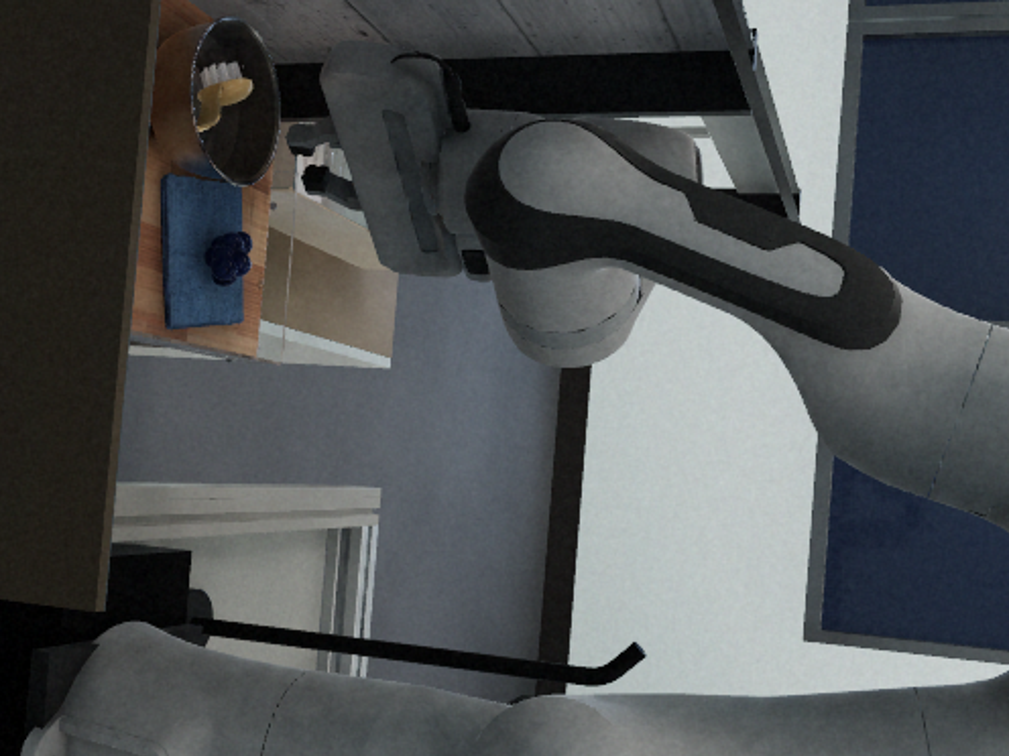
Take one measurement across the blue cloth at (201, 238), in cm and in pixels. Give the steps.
Physical size: about 10.8 cm
Opposite edges: (200, 179), (203, 327)
Size in pixels = sqrt((203 - 200)^2 + (327 - 179)^2) = 148 px
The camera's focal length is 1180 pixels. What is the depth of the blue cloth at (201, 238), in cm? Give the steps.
Depth = focal length * physical size / size in pixels = 1180 * 10.8 / 148 = 86.1 cm
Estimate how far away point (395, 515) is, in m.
2.569
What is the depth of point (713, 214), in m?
0.666
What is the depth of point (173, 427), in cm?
175.4
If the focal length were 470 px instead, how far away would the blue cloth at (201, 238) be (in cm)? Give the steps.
Depth = focal length * physical size / size in pixels = 470 * 10.8 / 148 = 34.3 cm
